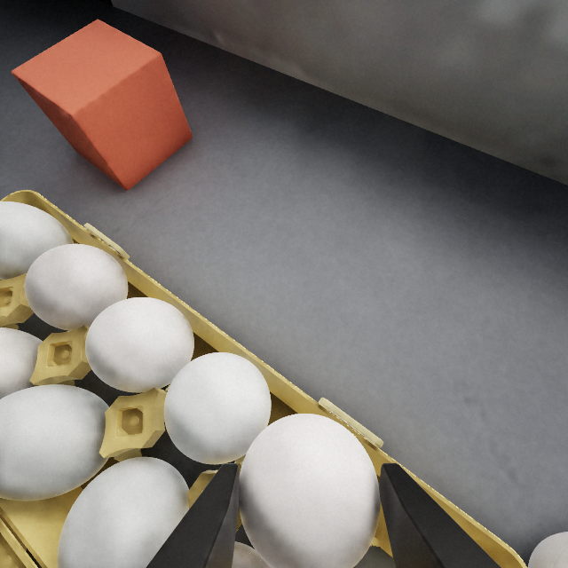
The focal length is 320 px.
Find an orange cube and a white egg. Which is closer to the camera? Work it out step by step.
Orange cube: at (129, 114), depth ≈ 18.2 cm
White egg: at (310, 524), depth ≈ 6.9 cm
Comparison: 6.9 < 18.2
Closer to the camera: white egg
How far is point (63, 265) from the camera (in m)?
0.125
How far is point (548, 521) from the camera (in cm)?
12.8
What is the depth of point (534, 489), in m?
0.133
